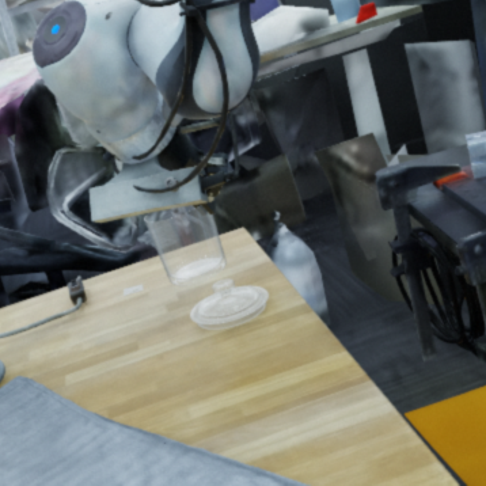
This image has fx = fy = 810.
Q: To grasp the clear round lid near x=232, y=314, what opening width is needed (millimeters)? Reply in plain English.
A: Roughly 57 mm.
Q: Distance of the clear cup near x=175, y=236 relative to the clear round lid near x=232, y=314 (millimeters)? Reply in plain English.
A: Estimated: 168 mm.
